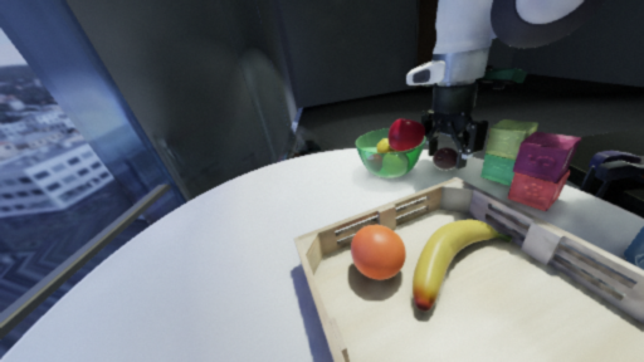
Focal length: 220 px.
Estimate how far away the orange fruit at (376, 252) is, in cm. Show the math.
Physical size ≈ 6.8 cm
Opposite edges: (351, 252), (406, 252)
Size in the image = 406 − 351 = 55 px
Depth = focal length × physical size ÷ size in the image = 220 × 6.8 ÷ 55 = 27.2 cm
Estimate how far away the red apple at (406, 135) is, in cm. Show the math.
Physical size ≈ 7.1 cm
Opposite edges: (388, 131), (422, 139)
Size in the image = √((422 − 388)² + (139 − 131)²) = 35 px
Depth = focal length × physical size ÷ size in the image = 220 × 7.1 ÷ 35 = 44.6 cm
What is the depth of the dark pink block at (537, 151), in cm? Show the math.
Physical size ≈ 7.9 cm
Opposite edges: (519, 147), (571, 160)
Size in the image = √((571 − 519)² + (160 − 147)²) = 54 px
Depth = focal length × physical size ÷ size in the image = 220 × 7.9 ÷ 54 = 32.2 cm
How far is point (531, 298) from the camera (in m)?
0.25
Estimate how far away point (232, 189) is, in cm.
60.2
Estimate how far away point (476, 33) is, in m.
0.34
